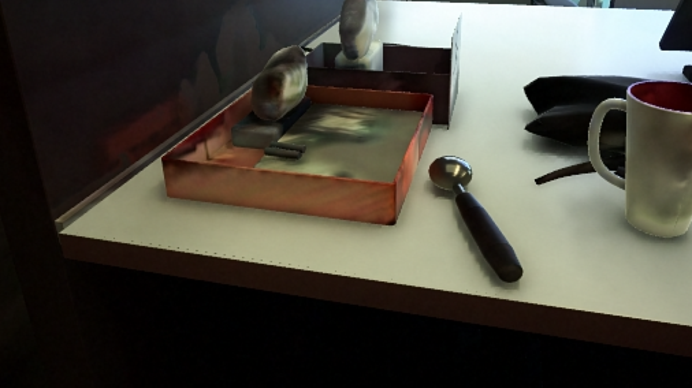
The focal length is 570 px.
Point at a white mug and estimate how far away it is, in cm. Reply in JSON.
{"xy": [672, 179], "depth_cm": 48.4}
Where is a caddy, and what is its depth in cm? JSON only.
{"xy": [419, 70], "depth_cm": 87.9}
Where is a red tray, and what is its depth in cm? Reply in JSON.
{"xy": [214, 157], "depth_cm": 67.1}
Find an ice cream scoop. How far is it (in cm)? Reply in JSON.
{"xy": [487, 231], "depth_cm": 49.0}
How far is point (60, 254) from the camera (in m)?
0.55
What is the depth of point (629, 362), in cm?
134.2
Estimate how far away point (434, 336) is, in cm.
142.6
